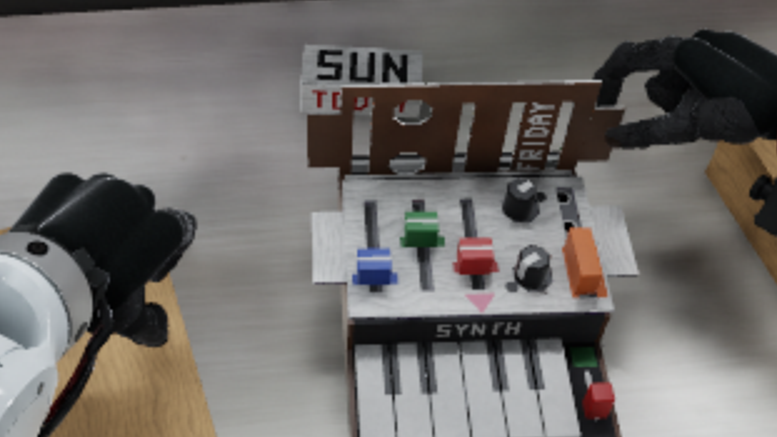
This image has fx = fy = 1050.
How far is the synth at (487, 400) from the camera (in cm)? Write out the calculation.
Physical span: about 19.4 cm
Opposite edges: (347, 386), (617, 414)
Span in pixels = sqrt((617 - 347)^2 + (414 - 386)^2) = 271 px
Distance from the camera = focal length * physical span / span in pixels = 1050 * 19.4 / 271 = 75.2 cm
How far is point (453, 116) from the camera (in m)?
0.804
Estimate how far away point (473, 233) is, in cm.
81.4
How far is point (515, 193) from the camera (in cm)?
80.6
